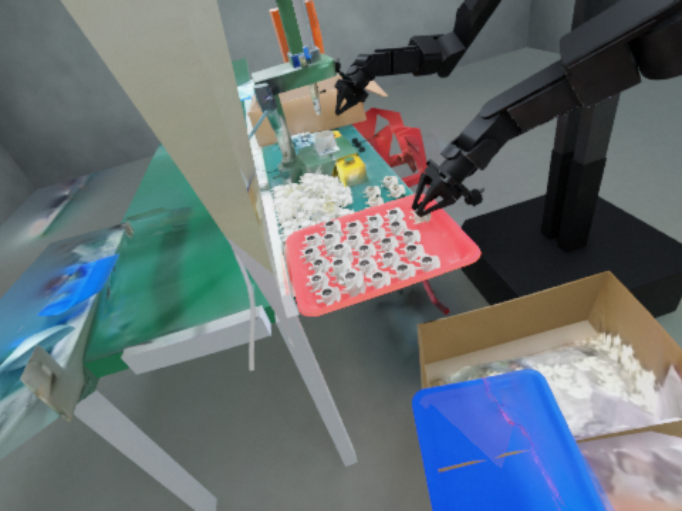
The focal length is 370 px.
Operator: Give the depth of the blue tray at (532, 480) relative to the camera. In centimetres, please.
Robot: 66.4 centimeters
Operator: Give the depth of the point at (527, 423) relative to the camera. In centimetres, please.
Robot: 73.3 centimeters
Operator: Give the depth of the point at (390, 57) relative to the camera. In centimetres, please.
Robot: 117.9 centimeters
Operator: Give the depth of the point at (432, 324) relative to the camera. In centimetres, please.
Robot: 106.3 centimeters
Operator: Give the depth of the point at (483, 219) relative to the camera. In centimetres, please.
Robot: 161.2 centimeters
